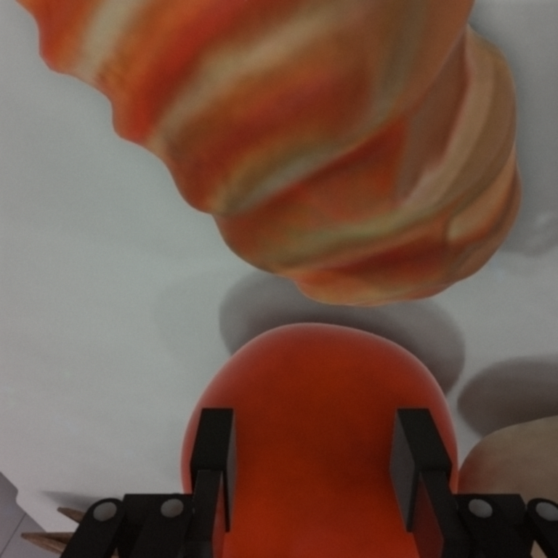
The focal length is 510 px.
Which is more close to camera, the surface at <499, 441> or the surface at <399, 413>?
the surface at <399, 413>
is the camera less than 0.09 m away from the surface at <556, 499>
nope
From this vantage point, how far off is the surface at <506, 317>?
0.135 m
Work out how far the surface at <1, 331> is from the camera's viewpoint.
0.226 m
